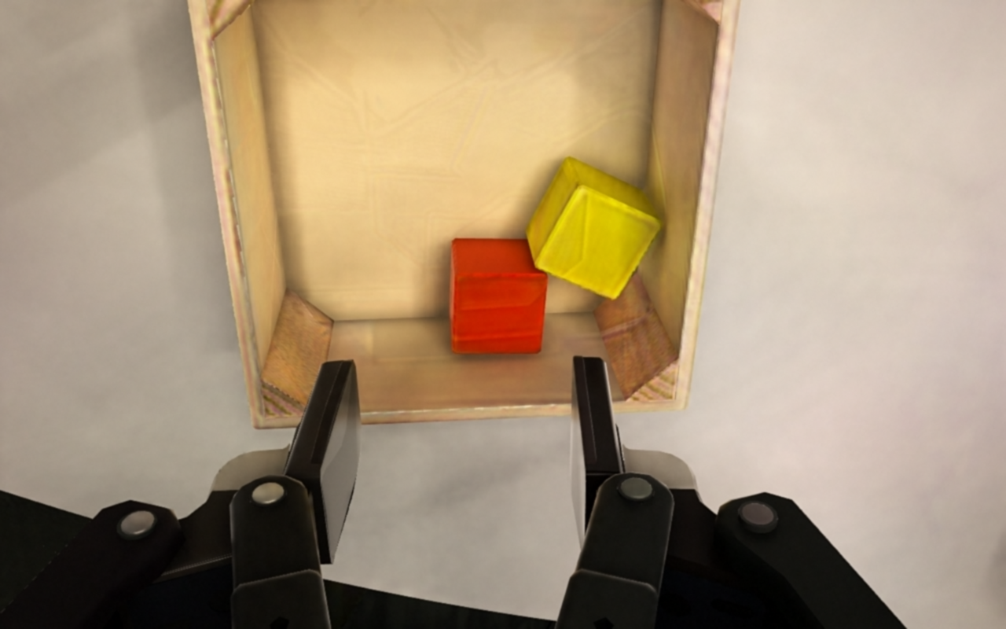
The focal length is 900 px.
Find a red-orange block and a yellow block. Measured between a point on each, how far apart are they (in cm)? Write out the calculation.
Red-orange block: at (501, 311), depth ≈ 28.5 cm
Yellow block: at (585, 231), depth ≈ 27.5 cm
Difference across the image ≈ 3.6 cm
Depth difference = 28.5 − 27.5 = 1.0 cm
Total distance = √(difference across the image² + depth difference²) = √(3.6² + 1.0²) = 3.7 cm
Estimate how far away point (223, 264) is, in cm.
30.5
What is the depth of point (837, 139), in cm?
30.2
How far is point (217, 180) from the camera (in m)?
0.227
